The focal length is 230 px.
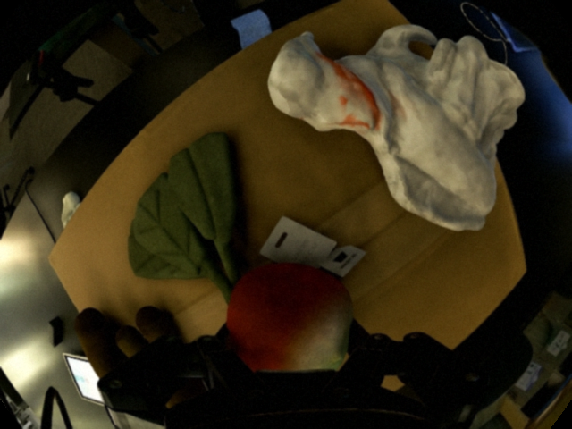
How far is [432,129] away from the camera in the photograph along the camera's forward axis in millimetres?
104

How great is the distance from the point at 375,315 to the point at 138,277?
0.207 metres

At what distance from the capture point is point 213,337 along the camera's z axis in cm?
10.6

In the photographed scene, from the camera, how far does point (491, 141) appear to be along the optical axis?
10.8 centimetres

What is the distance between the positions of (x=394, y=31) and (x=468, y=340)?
2.502 ft

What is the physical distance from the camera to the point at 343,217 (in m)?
0.164

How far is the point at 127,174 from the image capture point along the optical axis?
164 mm

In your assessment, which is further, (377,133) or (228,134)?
(228,134)

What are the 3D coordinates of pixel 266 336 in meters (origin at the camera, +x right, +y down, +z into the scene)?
(-0.010, 0.063, 0.110)

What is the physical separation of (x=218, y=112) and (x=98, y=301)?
0.222m

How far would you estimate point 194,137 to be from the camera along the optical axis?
0.160m

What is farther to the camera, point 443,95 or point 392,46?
point 392,46

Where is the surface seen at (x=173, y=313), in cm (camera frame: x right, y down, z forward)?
(-9.8, 8.6, 17.6)

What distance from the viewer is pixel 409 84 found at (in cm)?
10.5

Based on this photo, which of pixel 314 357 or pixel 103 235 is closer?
pixel 314 357

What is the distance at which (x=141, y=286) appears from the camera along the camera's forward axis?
0.174m

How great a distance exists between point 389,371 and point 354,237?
0.096 m

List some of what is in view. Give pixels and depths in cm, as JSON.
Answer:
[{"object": "small dark block", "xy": [54, 335], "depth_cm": 43.0}, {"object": "plush radish", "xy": [296, 330], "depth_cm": 11.2}]
